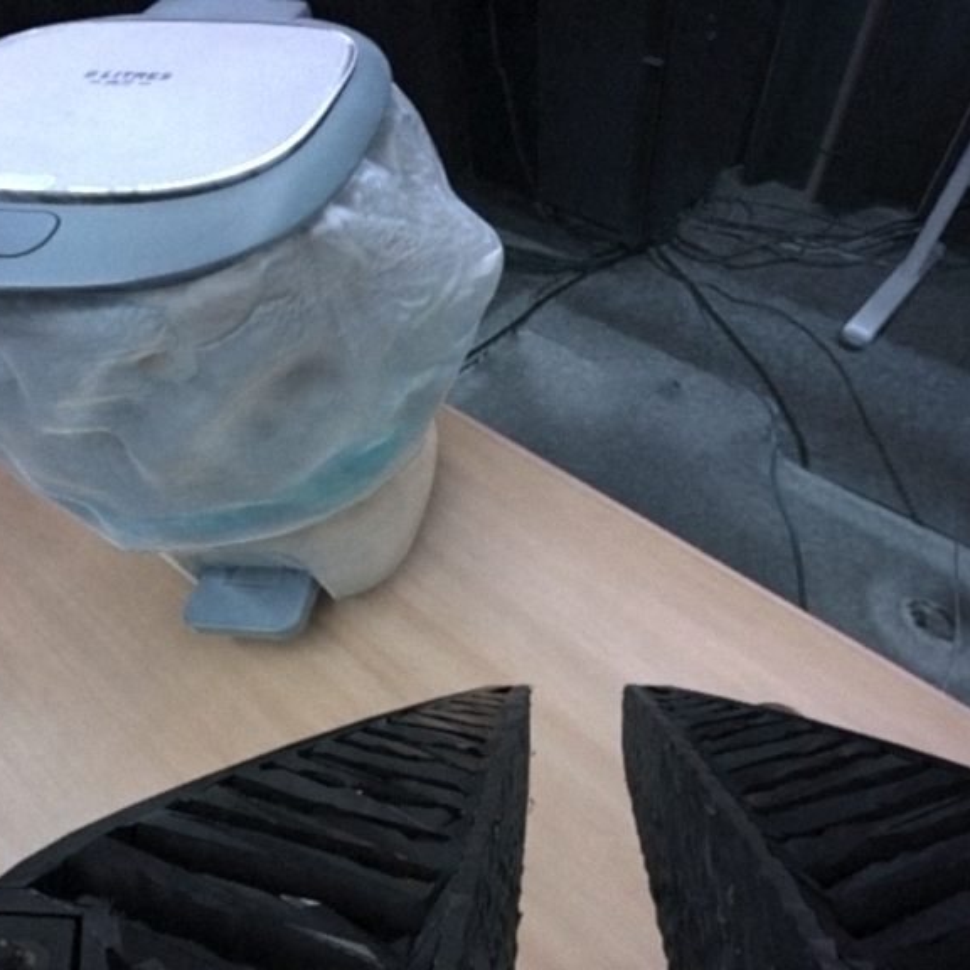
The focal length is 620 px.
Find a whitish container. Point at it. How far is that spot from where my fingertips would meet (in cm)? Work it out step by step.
Where the fingertips would meet: pixel (576, 719), depth ~ 8.1 cm
Whitish container: pixel (341, 312), depth ~ 23.5 cm
Ahead = object depth - fingertip depth = 23.5 - 8.1 = 15.4 cm
Right of the fingertips ~ -8.1 cm
Down from the fingertips ~ -9.7 cm
Straight-line distance = sqrt(ahead**2 + right**2 + down**2) = sqrt(15.4**2 + (-8.1)**2 + (-9.7)**2) = 19.9 cm
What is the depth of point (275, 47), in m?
0.26
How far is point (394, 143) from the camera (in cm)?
25.4
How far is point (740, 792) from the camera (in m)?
0.04
